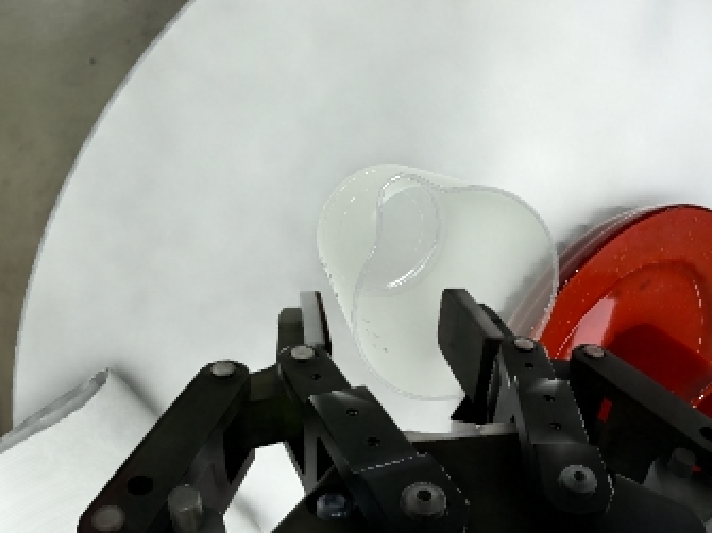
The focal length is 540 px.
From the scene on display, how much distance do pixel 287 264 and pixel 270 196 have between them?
35mm

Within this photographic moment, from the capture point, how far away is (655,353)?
292 millimetres

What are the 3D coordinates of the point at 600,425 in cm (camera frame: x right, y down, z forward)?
(6.7, 4.1, 13.0)

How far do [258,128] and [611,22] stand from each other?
0.206m

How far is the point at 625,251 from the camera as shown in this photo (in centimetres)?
28.0

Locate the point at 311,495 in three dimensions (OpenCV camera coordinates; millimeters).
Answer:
(-7, 39, 84)

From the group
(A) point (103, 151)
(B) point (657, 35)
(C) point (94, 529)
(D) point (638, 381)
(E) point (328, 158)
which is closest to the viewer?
(C) point (94, 529)

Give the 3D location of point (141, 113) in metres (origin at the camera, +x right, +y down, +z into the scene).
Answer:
(-0.090, -0.067, 0.210)

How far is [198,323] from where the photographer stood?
0.251 m

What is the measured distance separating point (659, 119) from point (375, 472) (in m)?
0.312

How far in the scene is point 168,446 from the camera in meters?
0.090

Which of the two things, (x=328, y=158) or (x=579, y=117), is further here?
(x=579, y=117)

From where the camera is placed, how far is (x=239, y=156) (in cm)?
23.0

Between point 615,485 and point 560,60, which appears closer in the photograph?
point 615,485

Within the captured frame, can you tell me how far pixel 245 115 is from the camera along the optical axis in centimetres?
22.4

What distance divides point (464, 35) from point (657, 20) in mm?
140

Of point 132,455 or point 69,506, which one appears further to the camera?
point 69,506

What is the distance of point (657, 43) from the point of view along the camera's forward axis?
0.899ft

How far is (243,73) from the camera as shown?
0.714 feet

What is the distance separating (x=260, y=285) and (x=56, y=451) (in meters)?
0.134

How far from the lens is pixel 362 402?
98mm

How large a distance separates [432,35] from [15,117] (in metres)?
0.851

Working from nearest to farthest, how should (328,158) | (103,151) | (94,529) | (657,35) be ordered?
(94,529) < (103,151) < (328,158) < (657,35)
